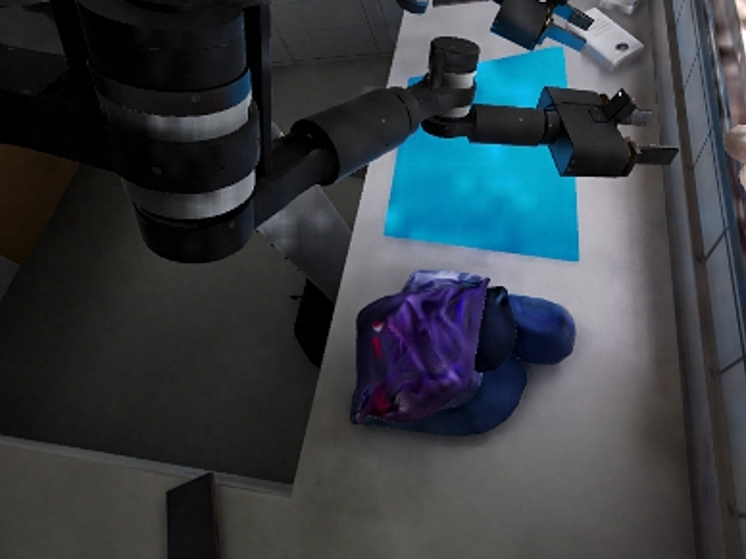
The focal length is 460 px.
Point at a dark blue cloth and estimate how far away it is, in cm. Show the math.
Pixel: (556, 333)
Edge pixels: (542, 298), (542, 364)
Size in the image = 364 - 298 = 66 px
Actual size ~ 9.2 cm
Distance = focal length * actual size / size in the image = 460 * 9.2 / 66 = 64.1 cm
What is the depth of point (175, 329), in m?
1.782
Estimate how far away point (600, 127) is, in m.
0.573
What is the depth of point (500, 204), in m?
0.787
